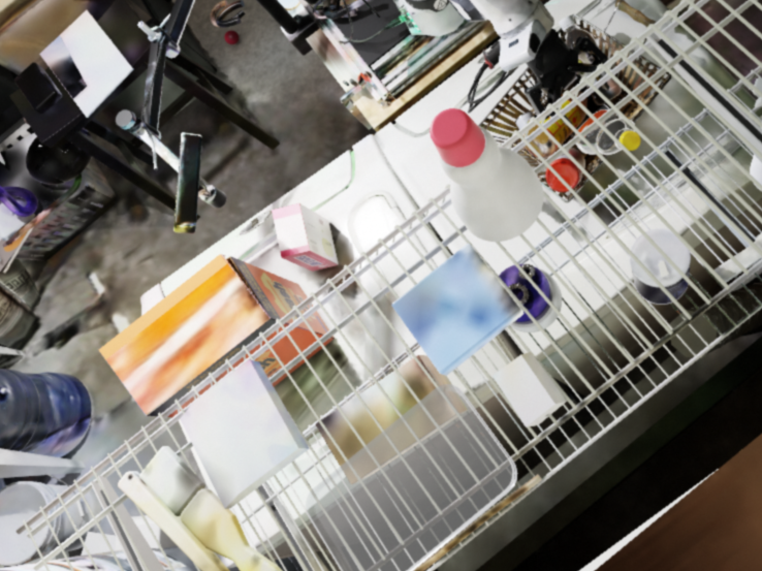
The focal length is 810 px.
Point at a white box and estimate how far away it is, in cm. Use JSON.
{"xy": [226, 418], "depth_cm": 91.0}
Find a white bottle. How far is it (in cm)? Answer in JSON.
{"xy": [499, 191], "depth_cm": 83.1}
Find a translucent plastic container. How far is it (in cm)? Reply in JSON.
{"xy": [407, 509], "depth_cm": 86.3}
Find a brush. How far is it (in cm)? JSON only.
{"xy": [214, 534], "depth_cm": 88.8}
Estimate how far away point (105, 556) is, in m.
1.569
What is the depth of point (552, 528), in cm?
224.4
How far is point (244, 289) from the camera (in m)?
1.439
